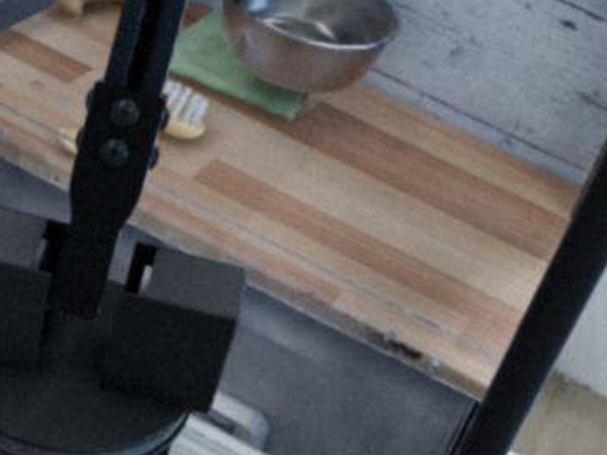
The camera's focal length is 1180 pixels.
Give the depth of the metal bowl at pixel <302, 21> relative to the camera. Roughly 811 mm
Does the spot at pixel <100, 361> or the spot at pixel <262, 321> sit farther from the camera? The spot at pixel <262, 321>
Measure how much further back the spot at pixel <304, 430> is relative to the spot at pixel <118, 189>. Roughly 314 mm
